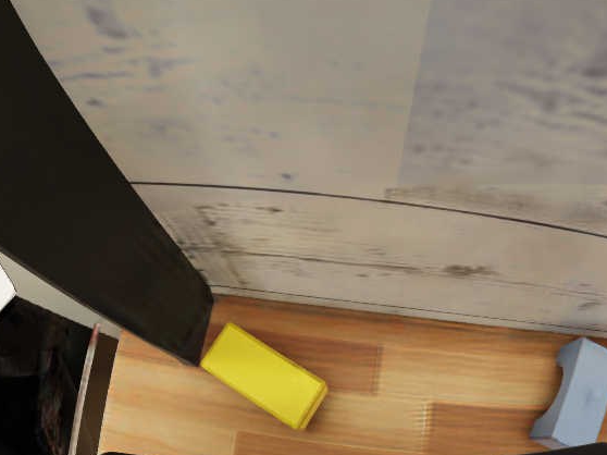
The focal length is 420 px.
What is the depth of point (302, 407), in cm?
19.6
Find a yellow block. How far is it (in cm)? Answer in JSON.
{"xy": [283, 400], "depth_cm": 19.7}
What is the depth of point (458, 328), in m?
0.242
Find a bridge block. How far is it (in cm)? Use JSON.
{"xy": [593, 372], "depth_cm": 20.4}
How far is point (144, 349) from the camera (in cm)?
23.4
